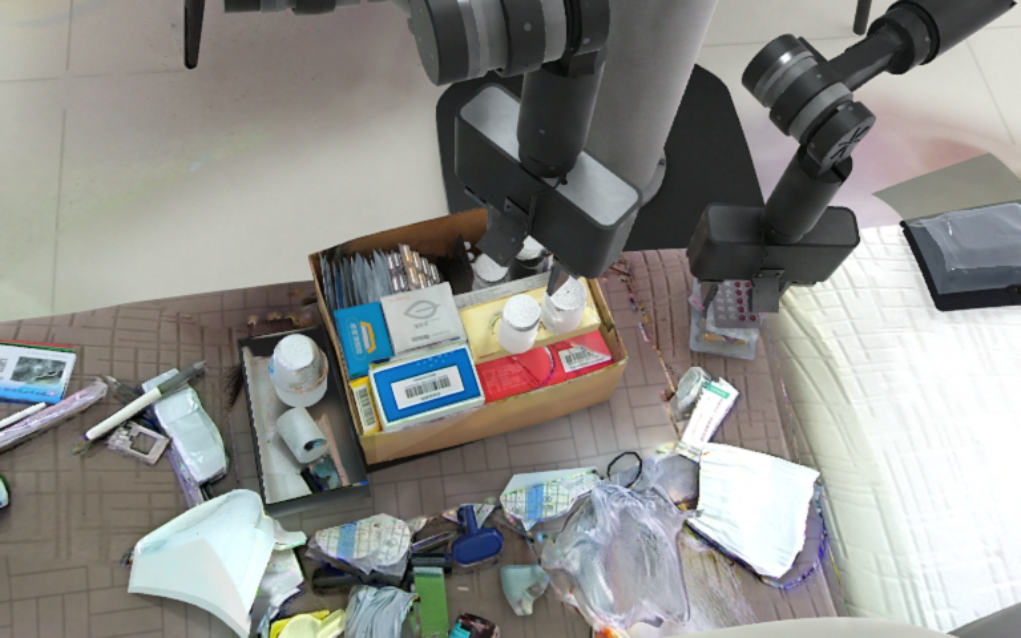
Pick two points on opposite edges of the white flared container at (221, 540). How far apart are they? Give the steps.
Physical size ≈ 11.2 cm
Edge pixels: (184, 601), (252, 491)
Size in pixels = √((252 - 184)² + (601 - 491)²) = 129 px
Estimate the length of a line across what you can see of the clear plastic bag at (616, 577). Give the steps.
Physical size ≈ 12.9 cm
Edge pixels: (610, 626), (629, 487)
Size in pixels = √((629 - 610)² + (626 - 487)²) = 140 px
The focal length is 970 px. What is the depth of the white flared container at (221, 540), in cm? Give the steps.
Distance from the camera = focal length × physical size / size in pixels = 970 × 11.2 / 129 = 84.2 cm
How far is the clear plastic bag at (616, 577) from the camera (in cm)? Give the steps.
Distance from the camera = focal length × physical size / size in pixels = 970 × 12.9 / 140 = 89.4 cm
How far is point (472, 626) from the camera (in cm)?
86.9
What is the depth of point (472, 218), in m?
0.997
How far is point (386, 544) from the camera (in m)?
0.930
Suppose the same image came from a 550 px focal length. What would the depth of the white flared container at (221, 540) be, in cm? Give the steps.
Distance from the camera = focal length × physical size / size in pixels = 550 × 11.2 / 129 = 47.8 cm
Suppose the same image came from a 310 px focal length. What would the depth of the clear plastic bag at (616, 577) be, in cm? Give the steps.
Distance from the camera = focal length × physical size / size in pixels = 310 × 12.9 / 140 = 28.6 cm
